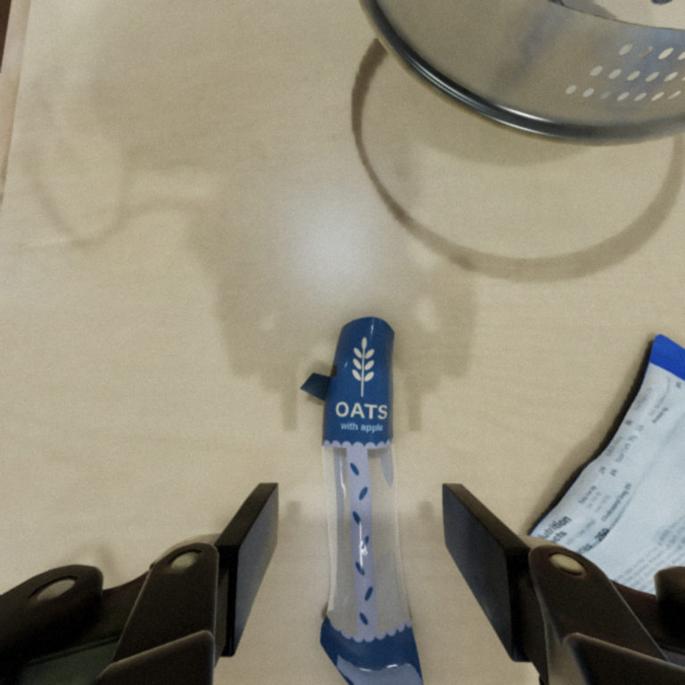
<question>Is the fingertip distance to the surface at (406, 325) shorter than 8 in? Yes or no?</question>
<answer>Yes</answer>
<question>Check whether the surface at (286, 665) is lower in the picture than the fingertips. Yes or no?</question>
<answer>Yes</answer>
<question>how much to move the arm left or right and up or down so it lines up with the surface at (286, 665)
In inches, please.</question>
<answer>1.3 in left, then 3.6 in down</answer>
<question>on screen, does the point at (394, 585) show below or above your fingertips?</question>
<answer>Below</answer>
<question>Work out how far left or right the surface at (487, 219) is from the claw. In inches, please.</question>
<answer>3.3 in right</answer>
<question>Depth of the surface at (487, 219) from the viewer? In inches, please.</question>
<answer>6.1 in</answer>
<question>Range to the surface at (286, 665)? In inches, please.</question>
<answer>4.8 in</answer>
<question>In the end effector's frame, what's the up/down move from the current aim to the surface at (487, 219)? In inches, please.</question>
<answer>5.6 in up</answer>
